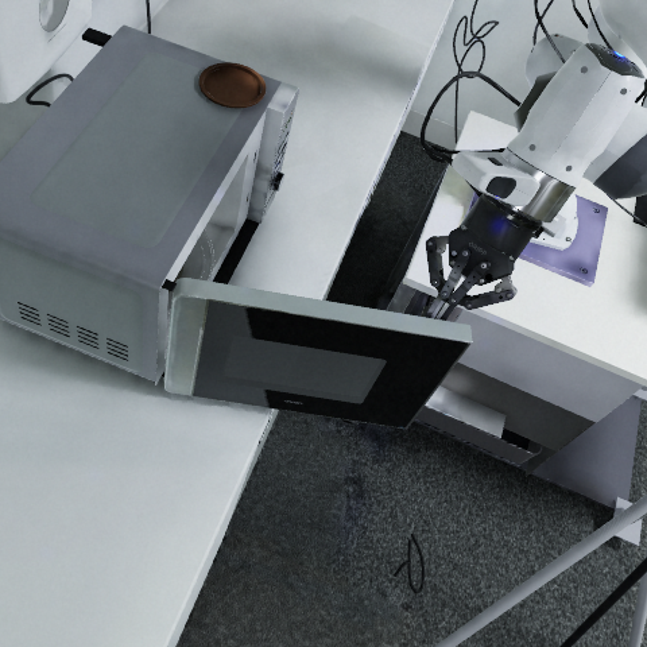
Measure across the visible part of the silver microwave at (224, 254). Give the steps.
Actual size ≈ 48.4 cm
Edge pixels: (166, 390), (297, 87)
Size in the image = √((297 - 166)² + (390 - 87)²) = 330 px
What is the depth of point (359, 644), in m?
1.747
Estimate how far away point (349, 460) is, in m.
2.013
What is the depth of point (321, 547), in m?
1.863
